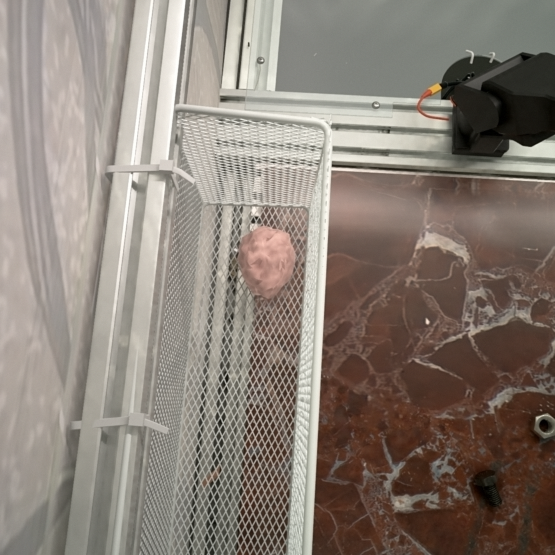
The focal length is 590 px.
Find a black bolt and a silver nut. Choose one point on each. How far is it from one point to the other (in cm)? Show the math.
Black bolt: at (484, 479), depth ~ 60.1 cm
Silver nut: at (549, 419), depth ~ 62.2 cm
Gap across the image ~ 9.5 cm
Depth gap = 62.2 - 60.1 = 2.1 cm
Distance = sqrt(gap across the image**2 + depth gap**2) = sqrt(9.5**2 + 2.1**2) = 9.7 cm
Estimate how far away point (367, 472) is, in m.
0.627
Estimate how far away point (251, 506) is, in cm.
62.2
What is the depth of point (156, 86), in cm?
33.6
